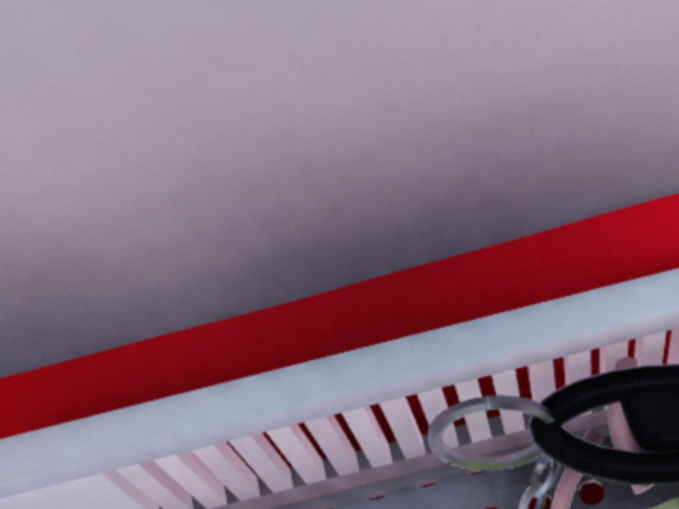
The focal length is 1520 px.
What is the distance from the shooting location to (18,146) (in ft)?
0.814

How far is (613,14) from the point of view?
0.810 feet

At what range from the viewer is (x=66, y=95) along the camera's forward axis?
0.237 metres

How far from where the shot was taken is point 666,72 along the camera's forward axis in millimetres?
269

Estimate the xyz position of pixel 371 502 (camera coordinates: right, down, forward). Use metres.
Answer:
(0.006, 0.044, 0.269)

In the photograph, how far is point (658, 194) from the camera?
317mm

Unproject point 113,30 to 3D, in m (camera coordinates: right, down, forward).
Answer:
(-0.033, -0.033, 0.224)

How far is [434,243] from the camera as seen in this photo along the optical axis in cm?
31.7

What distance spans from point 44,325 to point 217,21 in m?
0.108

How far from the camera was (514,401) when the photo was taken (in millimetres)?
231

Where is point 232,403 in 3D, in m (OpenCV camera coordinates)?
(-0.016, 0.023, 0.232)

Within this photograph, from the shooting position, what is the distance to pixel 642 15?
24.9 centimetres

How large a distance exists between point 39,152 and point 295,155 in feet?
0.147

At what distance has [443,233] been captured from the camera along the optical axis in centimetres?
31.3

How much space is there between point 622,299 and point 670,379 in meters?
0.016

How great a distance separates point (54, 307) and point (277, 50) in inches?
3.71
